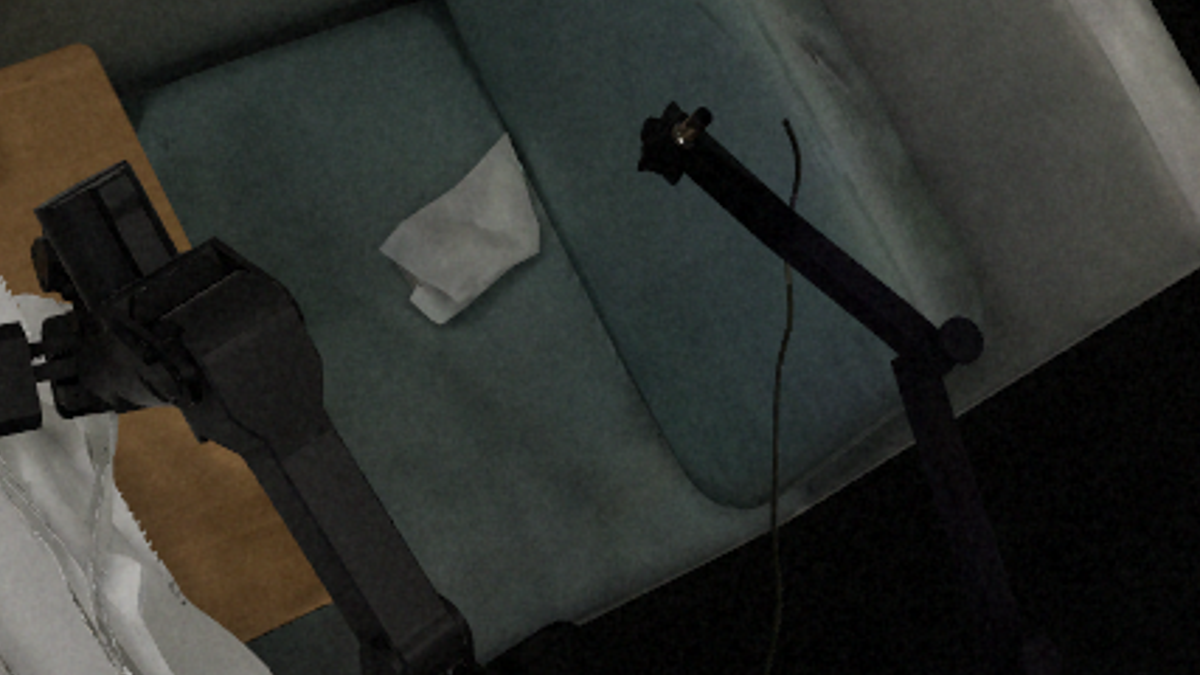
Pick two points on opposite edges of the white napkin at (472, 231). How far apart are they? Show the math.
Real size ≈ 9.2 cm
Edge pixels: (441, 195), (506, 269)
Size in pixels = √((506 − 441)² + (269 − 195)²) = 98 px
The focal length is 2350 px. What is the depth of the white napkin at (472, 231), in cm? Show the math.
Depth = focal length × real size ÷ size in pixels = 2350 × 9.2 ÷ 98 = 220.6 cm
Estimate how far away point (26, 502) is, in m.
1.425
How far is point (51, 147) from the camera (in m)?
1.787
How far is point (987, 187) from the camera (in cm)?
188.5
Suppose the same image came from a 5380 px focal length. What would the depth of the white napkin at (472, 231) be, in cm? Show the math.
Depth = focal length × real size ÷ size in pixels = 5380 × 9.2 ÷ 98 = 505.1 cm
